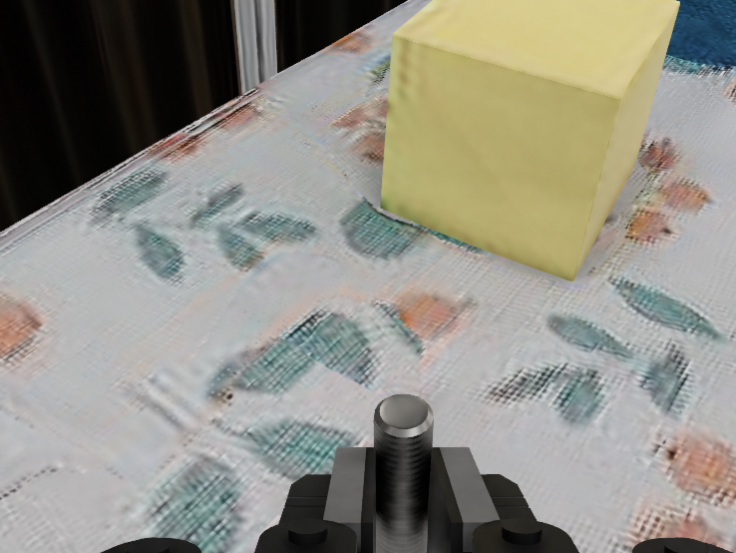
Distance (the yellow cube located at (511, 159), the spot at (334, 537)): 17 centimeters.
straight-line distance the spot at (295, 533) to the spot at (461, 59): 17 centimeters.
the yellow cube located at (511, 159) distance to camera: 26 centimeters.
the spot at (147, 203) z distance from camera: 29 centimeters.
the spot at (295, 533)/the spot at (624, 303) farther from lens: The spot at (624, 303).
